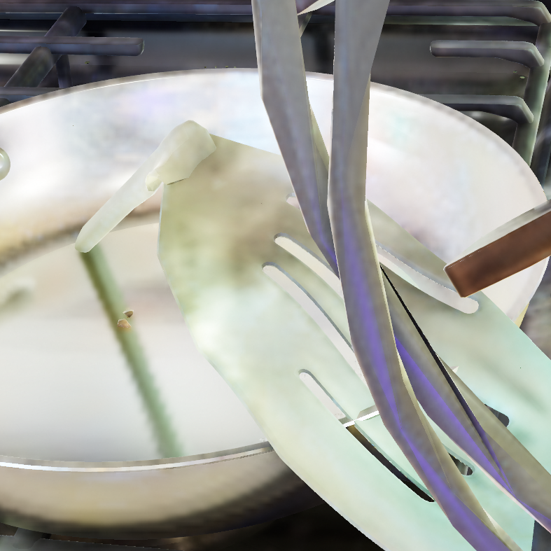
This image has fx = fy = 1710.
Find the depth of point (330, 402). Report lengths in millimetres. Use a full sentence.
From the look of it, point (330, 402) is 584 mm from the camera.
Which one is farther, camera-wise: the slotted spatula seen at (226, 239) or point (510, 0)? Use a full sentence.
Depth comparison of the slotted spatula seen at (226, 239) and point (510, 0): the farther is point (510, 0).
What's the distance from my viewpoint to point (106, 197) (millimetres)? Use a full sentence.
The photo places point (106, 197) at a depth of 708 mm.
Point (199, 201) vs point (342, 125): is the first one nearer the camera? Return a boolean.
false
What's the distance to point (134, 493) from the camera position (millimetres)? Use a full sentence.
In camera coordinates, point (134, 493) has a depth of 493 mm.
How far does point (480, 254) lie from the point of view of this shot (millimetres)? Use a full sentence.
Measured from the camera, point (480, 254) is 340 mm away.
